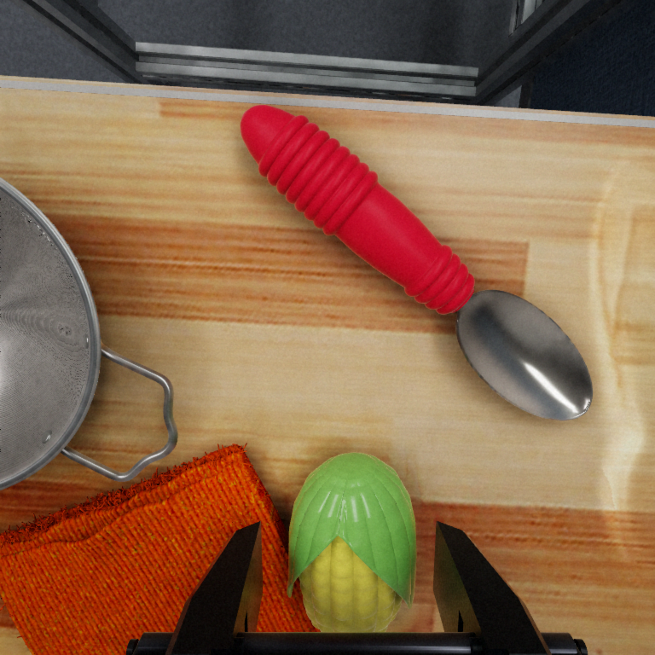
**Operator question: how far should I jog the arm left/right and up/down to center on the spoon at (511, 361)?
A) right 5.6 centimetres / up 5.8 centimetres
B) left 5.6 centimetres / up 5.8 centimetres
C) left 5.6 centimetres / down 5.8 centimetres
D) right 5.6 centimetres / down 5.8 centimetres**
A

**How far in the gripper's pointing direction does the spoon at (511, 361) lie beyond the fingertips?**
2.3 centimetres.

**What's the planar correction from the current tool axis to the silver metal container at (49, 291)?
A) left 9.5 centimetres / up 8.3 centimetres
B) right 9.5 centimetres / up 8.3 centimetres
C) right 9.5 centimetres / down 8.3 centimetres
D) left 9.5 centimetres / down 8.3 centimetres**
A

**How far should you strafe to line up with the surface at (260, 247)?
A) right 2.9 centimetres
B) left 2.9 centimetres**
B

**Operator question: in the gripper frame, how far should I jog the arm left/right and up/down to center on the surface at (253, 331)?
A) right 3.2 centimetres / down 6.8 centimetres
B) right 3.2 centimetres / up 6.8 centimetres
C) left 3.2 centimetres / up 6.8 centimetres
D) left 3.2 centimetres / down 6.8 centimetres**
C

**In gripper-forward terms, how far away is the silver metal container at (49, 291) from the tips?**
1.7 centimetres.

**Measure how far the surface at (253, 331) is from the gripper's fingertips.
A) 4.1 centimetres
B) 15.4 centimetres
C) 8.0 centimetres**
C

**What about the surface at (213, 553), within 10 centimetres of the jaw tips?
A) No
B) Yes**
B

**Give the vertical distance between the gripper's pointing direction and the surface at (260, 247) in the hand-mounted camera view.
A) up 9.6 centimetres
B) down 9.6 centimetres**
A

